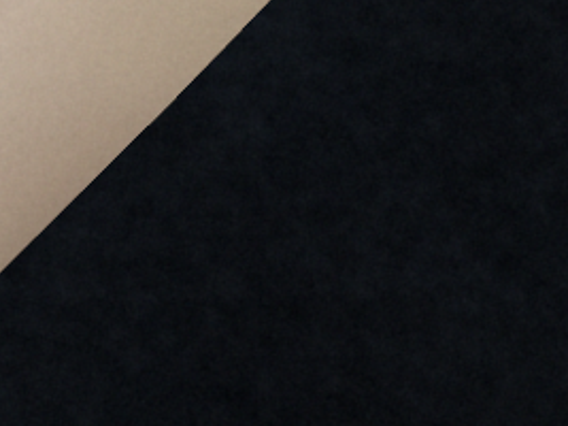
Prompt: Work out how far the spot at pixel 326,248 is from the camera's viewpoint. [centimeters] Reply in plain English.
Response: Measured from the camera, the spot at pixel 326,248 is 27.6 cm away.

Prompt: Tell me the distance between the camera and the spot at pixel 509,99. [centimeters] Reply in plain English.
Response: Measured from the camera, the spot at pixel 509,99 is 27.0 cm away.

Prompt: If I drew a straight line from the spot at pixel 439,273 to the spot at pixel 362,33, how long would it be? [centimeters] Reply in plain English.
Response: The real-world distance between the spot at pixel 439,273 and the spot at pixel 362,33 is approximately 4.8 cm.

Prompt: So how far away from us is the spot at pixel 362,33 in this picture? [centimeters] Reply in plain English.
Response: The camera's distance to the spot at pixel 362,33 comes out to 27.4 cm.

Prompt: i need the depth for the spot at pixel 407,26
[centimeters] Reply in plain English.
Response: Relative to the camera, the spot at pixel 407,26 sits at a depth of 27.3 cm.

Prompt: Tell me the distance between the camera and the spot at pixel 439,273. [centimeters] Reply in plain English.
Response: Along the camera's viewing axis, the spot at pixel 439,273 is 27.2 cm out.

